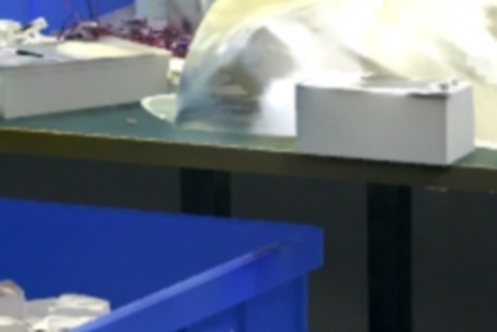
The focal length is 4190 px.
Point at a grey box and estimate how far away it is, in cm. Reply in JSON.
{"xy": [443, 117], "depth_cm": 370.4}
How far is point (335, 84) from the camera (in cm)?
374.8
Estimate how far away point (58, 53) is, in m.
4.000
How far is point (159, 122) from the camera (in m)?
3.903
